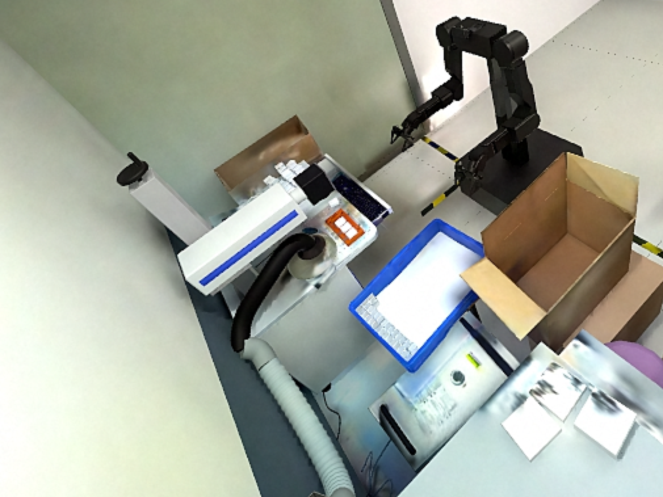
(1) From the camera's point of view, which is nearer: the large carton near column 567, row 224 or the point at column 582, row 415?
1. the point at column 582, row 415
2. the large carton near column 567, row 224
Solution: 1.
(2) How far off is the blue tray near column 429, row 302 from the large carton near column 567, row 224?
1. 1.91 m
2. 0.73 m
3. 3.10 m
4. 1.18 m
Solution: 2.
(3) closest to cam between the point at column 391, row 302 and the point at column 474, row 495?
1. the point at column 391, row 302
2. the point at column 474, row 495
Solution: 2.
